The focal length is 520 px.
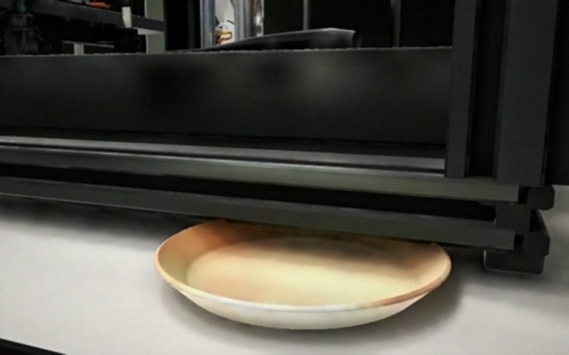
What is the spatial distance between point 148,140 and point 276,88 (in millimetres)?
86

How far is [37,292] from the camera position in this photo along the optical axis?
15.3 cm

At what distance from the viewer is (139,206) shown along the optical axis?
193 millimetres

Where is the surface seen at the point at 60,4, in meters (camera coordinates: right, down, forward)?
(-0.404, -0.311, 0.931)

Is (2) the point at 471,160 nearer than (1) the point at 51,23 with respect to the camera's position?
Yes

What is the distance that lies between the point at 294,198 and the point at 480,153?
6.1 centimetres

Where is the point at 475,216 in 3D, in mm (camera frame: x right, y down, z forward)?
(57, 12, 156)

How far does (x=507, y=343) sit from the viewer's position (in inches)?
4.88

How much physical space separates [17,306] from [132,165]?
0.07 metres

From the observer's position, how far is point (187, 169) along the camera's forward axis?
0.18 meters

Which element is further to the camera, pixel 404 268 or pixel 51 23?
pixel 51 23

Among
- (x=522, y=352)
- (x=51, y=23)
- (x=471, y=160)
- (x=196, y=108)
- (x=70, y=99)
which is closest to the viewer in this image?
(x=522, y=352)

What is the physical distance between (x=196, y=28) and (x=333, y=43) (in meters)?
0.37

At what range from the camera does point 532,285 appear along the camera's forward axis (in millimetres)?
160

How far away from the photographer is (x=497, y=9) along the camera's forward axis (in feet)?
0.47

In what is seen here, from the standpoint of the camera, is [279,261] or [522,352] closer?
[522,352]

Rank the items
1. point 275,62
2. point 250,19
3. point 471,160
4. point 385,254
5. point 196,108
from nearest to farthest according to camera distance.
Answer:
1. point 471,160
2. point 385,254
3. point 275,62
4. point 196,108
5. point 250,19

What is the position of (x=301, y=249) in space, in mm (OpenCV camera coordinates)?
(6, 26, 185)

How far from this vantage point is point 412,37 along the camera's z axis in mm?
644

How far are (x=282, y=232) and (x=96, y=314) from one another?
0.264 feet

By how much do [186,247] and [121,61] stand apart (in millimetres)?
159

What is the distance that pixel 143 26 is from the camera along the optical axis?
114.4cm

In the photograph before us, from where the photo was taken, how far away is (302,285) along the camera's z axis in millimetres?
152
